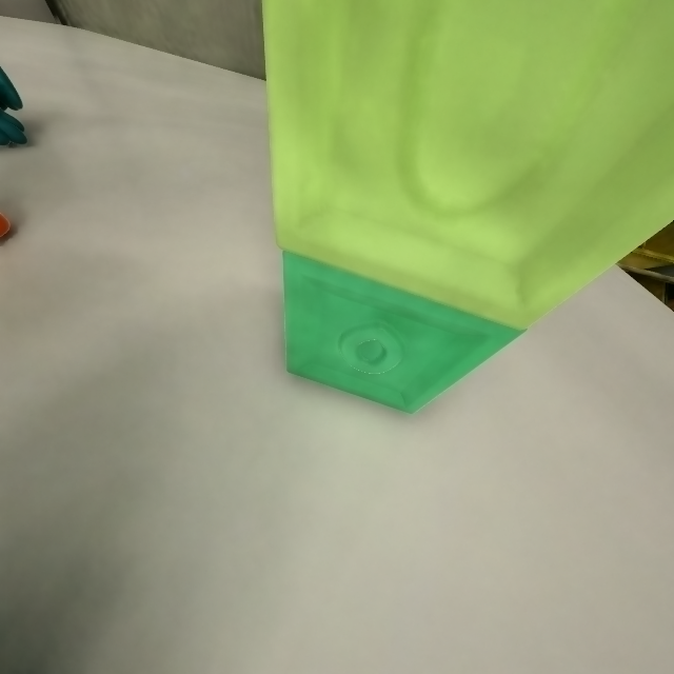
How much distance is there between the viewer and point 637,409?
10.8 cm

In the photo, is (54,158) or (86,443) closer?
(86,443)

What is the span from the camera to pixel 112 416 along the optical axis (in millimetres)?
67

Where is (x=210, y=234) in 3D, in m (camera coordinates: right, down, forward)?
(-0.079, -0.064, 0.133)

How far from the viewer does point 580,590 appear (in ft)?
0.202

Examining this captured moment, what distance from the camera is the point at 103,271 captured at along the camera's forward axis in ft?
0.330

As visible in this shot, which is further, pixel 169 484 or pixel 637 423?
pixel 637 423

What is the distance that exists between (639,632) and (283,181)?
5.62 inches

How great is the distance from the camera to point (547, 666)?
2.04 inches

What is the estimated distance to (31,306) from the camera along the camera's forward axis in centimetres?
8.4

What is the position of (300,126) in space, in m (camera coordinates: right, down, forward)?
(-0.005, -0.029, 0.029)

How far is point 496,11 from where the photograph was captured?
0.019 metres

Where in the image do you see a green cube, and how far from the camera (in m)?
(398, 352), 0.059 m

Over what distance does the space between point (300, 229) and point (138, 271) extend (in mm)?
112

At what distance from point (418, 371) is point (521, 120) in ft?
0.180

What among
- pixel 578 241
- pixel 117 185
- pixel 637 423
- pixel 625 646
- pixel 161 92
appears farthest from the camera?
pixel 161 92

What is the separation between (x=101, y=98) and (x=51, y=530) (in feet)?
1.488

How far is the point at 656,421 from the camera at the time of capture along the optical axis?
0.105 metres
